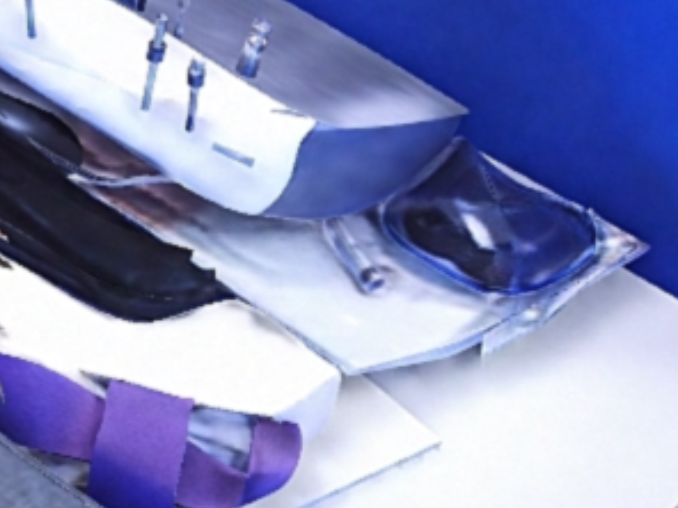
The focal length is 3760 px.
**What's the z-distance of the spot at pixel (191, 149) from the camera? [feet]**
4.8 feet.

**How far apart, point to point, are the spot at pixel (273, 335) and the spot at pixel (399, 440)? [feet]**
0.2 feet.

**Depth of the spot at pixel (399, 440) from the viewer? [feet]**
4.9 feet.

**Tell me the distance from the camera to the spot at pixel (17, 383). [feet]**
4.5 feet.

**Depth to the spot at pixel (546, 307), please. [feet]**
5.1 feet.

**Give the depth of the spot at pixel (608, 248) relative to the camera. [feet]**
5.2 feet.

